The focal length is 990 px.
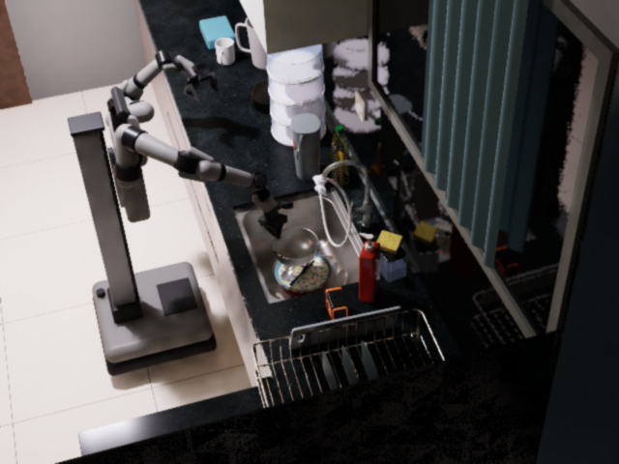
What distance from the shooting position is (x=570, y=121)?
2.147 metres

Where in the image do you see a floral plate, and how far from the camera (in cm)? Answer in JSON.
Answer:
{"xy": [314, 276], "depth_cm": 387.9}

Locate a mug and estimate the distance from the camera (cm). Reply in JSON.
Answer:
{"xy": [222, 48], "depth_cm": 455.9}

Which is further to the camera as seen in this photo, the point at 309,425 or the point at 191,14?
the point at 191,14

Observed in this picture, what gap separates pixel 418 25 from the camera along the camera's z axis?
2.931 meters

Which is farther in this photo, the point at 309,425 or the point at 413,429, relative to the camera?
the point at 413,429

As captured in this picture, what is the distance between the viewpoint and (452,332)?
3275 millimetres

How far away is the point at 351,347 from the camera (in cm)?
328.8

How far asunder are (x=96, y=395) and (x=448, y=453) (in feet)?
6.930

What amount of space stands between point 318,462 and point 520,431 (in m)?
0.589

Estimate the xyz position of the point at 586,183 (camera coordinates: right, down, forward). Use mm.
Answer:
(595, -105, 2116)

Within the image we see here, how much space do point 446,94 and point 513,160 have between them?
31.5cm

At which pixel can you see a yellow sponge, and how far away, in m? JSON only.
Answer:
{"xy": [395, 240], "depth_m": 3.500}

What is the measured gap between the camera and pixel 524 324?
8.604ft

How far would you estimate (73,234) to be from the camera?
508.4 cm

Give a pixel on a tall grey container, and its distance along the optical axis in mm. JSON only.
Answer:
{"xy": [309, 146], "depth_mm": 3853}

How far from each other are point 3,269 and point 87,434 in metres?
2.036

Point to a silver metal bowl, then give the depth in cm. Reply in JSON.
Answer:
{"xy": [297, 244], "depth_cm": 385.3}

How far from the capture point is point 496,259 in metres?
2.745

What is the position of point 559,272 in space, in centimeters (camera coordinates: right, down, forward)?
(59.4, 9.5, 234.2)

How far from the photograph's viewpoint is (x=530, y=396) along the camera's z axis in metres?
2.599

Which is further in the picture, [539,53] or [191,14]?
[191,14]

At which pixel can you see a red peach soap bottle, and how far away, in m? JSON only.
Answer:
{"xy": [368, 272], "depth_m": 3.374}
